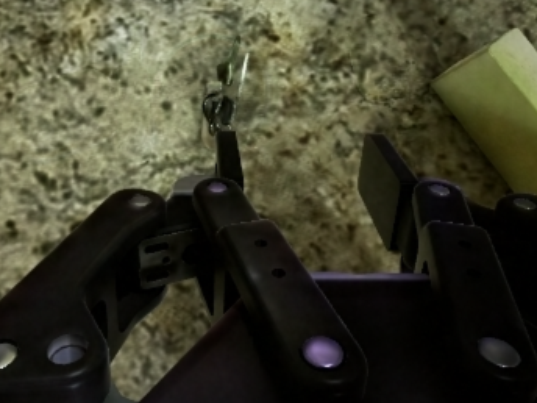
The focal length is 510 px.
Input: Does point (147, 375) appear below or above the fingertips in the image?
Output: Point (147, 375) appears below the fingertips in the image.
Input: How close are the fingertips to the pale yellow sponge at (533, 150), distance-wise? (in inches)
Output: I estimate 6.9 inches.
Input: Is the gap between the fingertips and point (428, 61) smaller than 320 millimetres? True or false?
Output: true
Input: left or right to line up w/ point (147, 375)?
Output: Left, that's it.
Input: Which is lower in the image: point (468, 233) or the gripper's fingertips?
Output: Point (468, 233) is lower in the image.
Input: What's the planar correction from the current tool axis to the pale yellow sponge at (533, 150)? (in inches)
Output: It's 5.7 inches to the right and 1.7 inches down in the gripper's frame.
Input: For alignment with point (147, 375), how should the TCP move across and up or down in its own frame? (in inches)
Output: The alignment correction needed for point (147, 375) in the gripper's own frame is 2.7 inches to the left and 6.5 inches down.
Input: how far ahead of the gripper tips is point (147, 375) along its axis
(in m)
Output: Approx. 0.061 metres.
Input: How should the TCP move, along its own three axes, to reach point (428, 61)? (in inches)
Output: In the end effector's own frame, reaching point (428, 61) takes a move of 4.3 inches to the right, 0.5 inches down and 6.3 inches forward.
